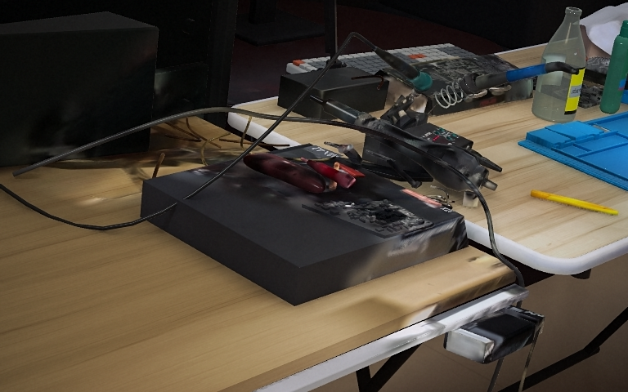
Need depth of the blue silicone work mat at [612, 148] from the camera. Use m.
=> Roughly 1.89 metres.
Report the depth value at the green bottle at [608, 96]. Use m.
=> Looks like 2.05 metres.
Kindly provide the distance between pixel [93, 66] and the green bottle at [608, 96]. Use m.
=> Roughly 0.84 metres in a straight line.
Distance of pixel [496, 59] from camera < 1 metre? Reply YES or NO.
=> NO
What's the length of the vector from the soldering iron at [418, 77] to the blue silicone work mat at [612, 148] in m?
=> It comes to 0.39 metres.
delta depth pixel [599, 36] vs the motherboard at [386, 220] in m?
=> Something like 0.83 metres.
Distance of pixel [598, 34] from the lens in m?
=> I'd estimate 2.31 metres.
